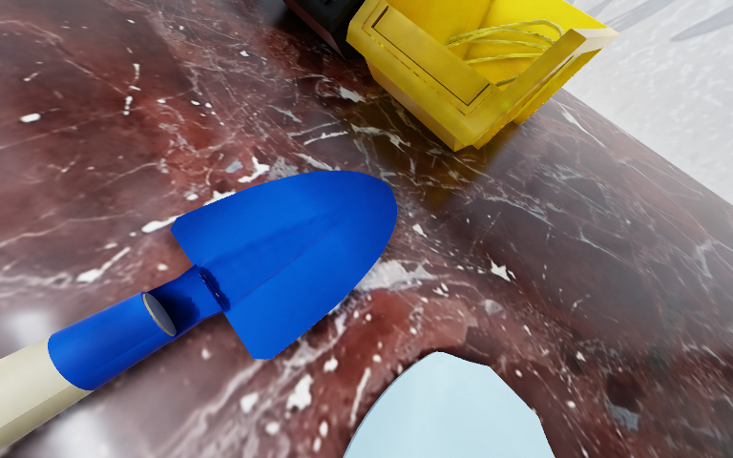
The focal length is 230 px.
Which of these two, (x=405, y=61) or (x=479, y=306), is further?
(x=405, y=61)

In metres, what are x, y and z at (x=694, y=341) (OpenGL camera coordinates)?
(0.201, -0.069, -0.140)

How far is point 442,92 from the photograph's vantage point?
5.28 inches

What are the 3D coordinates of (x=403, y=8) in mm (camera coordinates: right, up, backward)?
(26, 157, -162)

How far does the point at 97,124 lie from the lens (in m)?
0.101

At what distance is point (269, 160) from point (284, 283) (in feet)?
0.226

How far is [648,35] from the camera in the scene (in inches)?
11.93

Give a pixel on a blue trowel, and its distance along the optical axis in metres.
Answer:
[307, 258], 0.090 metres

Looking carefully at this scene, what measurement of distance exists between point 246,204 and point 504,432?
0.127m

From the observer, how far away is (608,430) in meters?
0.096

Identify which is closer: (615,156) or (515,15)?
(515,15)

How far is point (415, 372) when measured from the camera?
0.266ft

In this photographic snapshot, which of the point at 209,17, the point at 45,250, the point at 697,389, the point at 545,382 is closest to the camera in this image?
the point at 45,250

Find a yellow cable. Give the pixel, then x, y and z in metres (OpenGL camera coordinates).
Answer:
(507, 31), at (0.123, 0.173, -0.200)

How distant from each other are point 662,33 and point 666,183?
20.5 centimetres

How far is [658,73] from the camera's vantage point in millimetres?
311

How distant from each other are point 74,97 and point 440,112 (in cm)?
18.1

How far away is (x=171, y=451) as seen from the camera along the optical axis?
0.060 metres

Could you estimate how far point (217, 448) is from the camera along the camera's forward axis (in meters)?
0.063
